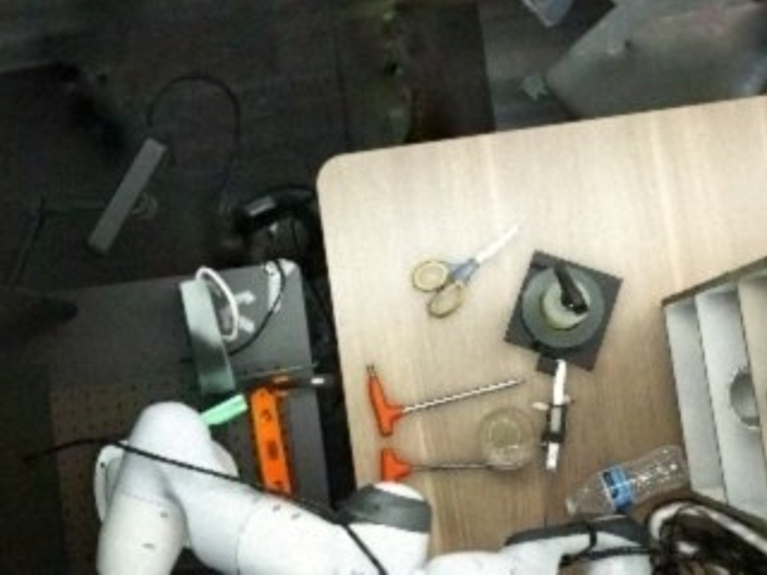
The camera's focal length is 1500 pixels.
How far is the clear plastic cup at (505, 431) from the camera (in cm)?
229.8
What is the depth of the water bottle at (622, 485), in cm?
230.5
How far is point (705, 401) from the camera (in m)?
2.358
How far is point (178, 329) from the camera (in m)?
2.415
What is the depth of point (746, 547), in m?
2.319
